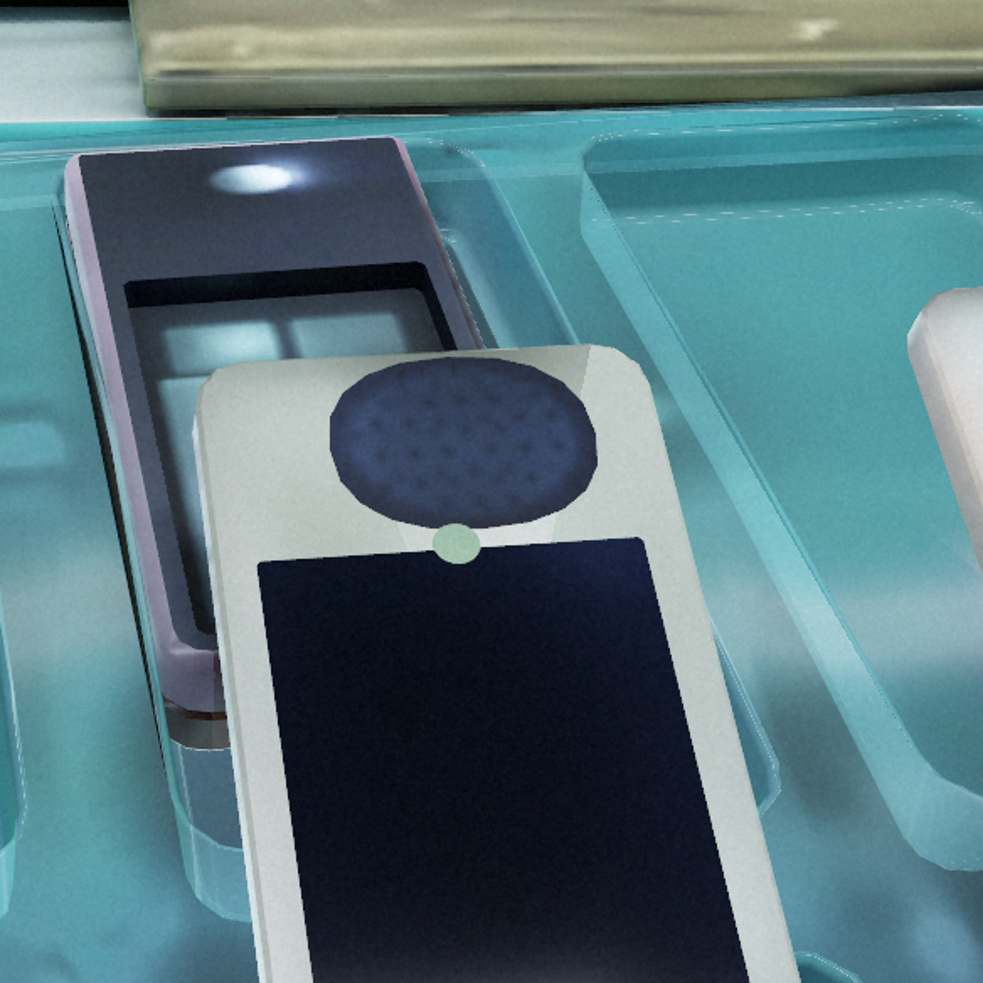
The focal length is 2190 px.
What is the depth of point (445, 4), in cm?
38.6
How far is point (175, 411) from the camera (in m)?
0.292
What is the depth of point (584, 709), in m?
0.228
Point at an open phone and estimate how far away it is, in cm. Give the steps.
Position in the image: (601, 916)
Endpoints: (237, 794), (737, 733)
Size in the image = √((737 − 237)² + (794 − 733)²) = 504 px
Actual size ≈ 5.3 cm
Distance from the camera = focal length × actual size ÷ size in the image = 2190 × 5.3 ÷ 504 = 23.0 cm
